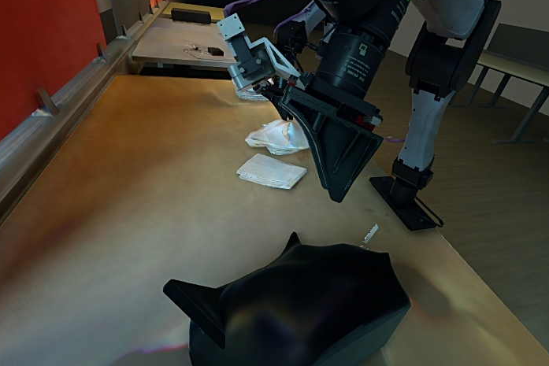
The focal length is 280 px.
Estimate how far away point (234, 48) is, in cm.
24.8
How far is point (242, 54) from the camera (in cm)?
24.9
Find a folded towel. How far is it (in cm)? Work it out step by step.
Location: (260, 169)
Opposite edges: (244, 164), (296, 181)
Apparent size = sqrt((296 - 244)^2 + (181 - 164)^2) = 55 px
Actual size: about 15.9 cm
Distance = focal length * actual size / apparent size = 280 * 15.9 / 55 = 80.9 cm
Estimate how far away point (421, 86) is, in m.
0.492
